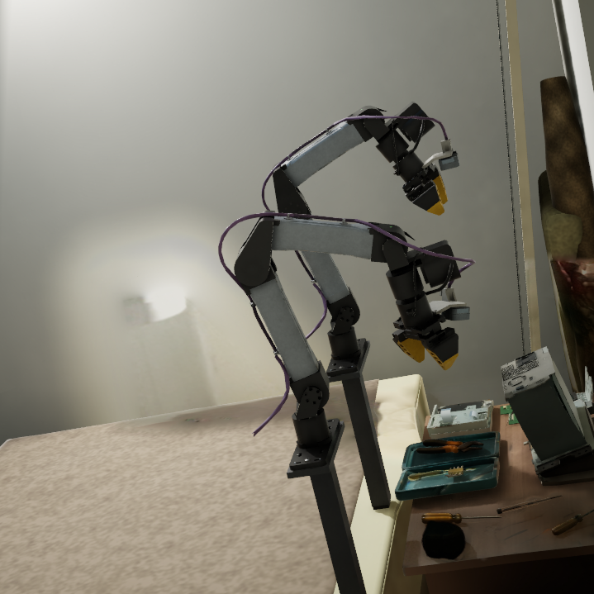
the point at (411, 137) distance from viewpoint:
2.57 meters.
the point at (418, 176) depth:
2.56 meters.
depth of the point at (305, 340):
2.20 meters.
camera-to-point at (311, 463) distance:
2.17 meters.
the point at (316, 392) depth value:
2.19 meters.
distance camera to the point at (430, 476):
2.46 meters.
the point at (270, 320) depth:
2.18 meters.
